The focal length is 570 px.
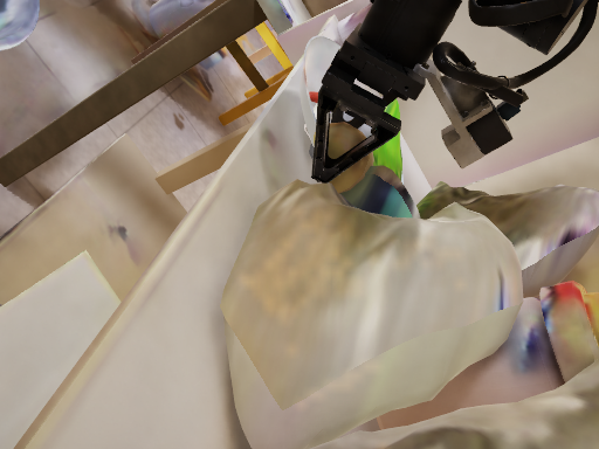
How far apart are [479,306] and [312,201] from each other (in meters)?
0.129

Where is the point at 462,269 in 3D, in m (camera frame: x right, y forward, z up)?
(0.103, 0.359, -0.029)

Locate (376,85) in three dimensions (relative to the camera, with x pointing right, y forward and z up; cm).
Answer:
(5.4, 39.7, 9.7)

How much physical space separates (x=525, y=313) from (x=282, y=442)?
19.1 cm

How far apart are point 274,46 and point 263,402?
170.6 cm

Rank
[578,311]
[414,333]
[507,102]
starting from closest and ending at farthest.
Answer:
1. [414,333]
2. [578,311]
3. [507,102]

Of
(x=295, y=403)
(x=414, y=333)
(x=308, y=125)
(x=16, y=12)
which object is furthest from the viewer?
(x=16, y=12)

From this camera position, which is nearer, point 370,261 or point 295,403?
point 295,403

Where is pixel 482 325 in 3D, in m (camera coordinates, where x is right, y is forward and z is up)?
(0.114, 0.353, -0.063)

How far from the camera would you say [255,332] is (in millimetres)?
327

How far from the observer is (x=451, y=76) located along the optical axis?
1.298 feet

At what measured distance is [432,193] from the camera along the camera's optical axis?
1.862 ft

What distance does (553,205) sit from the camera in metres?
0.490

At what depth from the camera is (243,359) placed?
32.2cm

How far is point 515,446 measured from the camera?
0.267 metres

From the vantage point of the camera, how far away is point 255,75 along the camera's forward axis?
171.2cm

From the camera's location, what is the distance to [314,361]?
32.4cm

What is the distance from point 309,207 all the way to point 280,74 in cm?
160.3

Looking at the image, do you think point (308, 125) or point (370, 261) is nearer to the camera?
point (370, 261)

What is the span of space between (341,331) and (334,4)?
60.7cm

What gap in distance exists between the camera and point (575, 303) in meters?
0.368

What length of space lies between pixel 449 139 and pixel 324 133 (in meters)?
0.103
